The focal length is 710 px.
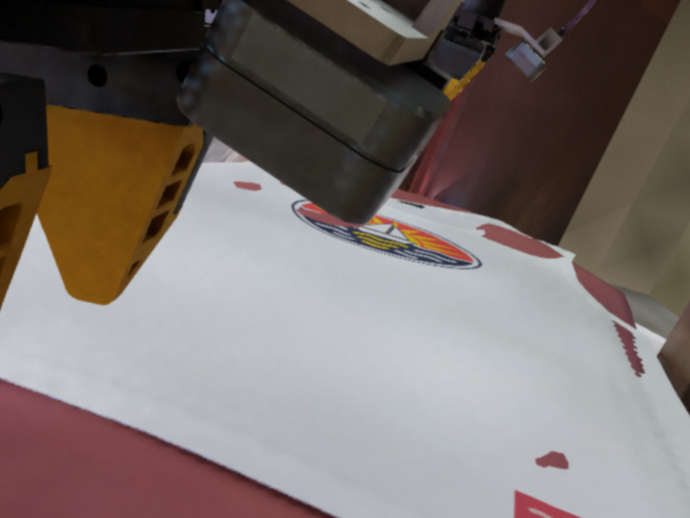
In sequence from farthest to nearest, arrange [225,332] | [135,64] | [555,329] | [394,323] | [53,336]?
[555,329]
[394,323]
[225,332]
[53,336]
[135,64]

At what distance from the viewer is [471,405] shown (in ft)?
1.17

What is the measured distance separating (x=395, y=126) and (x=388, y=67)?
2.4 centimetres

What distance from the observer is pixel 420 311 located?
479mm

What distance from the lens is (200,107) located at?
0.403ft

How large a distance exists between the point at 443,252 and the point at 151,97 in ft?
1.65

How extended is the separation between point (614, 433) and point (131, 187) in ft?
0.95

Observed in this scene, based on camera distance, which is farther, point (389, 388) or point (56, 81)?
point (389, 388)

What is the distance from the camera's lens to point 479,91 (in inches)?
79.92

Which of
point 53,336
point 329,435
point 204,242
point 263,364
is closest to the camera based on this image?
point 329,435

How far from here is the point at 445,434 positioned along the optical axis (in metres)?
0.32

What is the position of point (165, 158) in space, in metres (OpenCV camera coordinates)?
(-0.049, -0.027, 0.191)

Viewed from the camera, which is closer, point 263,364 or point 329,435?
point 329,435

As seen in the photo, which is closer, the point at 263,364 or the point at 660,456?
the point at 263,364

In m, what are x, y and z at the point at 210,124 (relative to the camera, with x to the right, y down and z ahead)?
(-0.023, -0.023, 0.123)

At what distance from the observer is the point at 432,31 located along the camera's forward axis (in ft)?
0.46

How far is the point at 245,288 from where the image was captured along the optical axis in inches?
16.52

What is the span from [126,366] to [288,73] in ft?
0.68

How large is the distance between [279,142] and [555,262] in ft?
2.34

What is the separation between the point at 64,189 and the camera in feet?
0.66

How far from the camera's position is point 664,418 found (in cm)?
43.4

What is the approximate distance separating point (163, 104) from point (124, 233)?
0.128ft

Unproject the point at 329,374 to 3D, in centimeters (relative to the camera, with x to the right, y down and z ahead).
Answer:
(-0.8, 5.7, 34.9)
